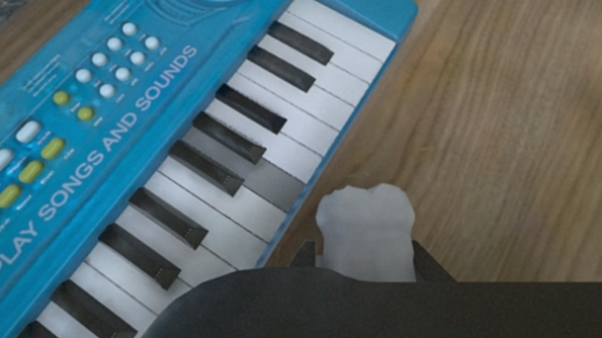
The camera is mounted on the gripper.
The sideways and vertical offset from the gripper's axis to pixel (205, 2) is 8 cm left and 8 cm up.
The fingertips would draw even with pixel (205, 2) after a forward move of 11 cm.
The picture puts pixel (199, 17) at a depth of 20 cm.
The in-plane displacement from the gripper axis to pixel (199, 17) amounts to 8 cm left and 7 cm up.
